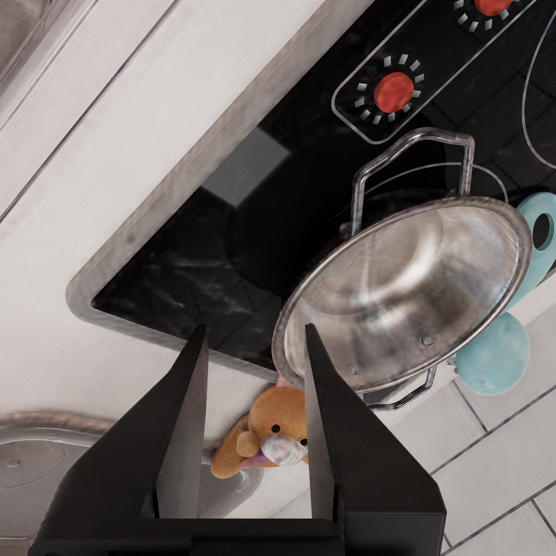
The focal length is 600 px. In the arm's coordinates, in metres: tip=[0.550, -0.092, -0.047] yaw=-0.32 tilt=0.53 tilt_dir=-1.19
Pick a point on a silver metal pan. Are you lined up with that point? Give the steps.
Silver metal pan: pixel (368, 296)
Where the gripper would land: (230, 279)
Offset right in the image ≈ 0.057 m
Offset up in the image ≈ -0.031 m
Image right, in the arm's axes = (cos(yaw), sin(yaw)) = (cos(-0.32), sin(-0.32)) = (0.949, -0.315)
Image up, in the arm's axes = (-sin(yaw), cos(yaw)) = (0.315, 0.949)
Move = offset right × image right + offset up × image up = 0.057 × (0.949, -0.315) + (-0.031) × (0.315, 0.949) = (0.044, -0.047) m
Goal = tip + move = (0.550, -0.092) + (0.044, -0.047) = (0.594, -0.139) m
Distance to move = √(0.044² + (-0.047)²) = 0.064 m
Lined up (within 0.02 m)? 0.064 ≥ 0.02, so no
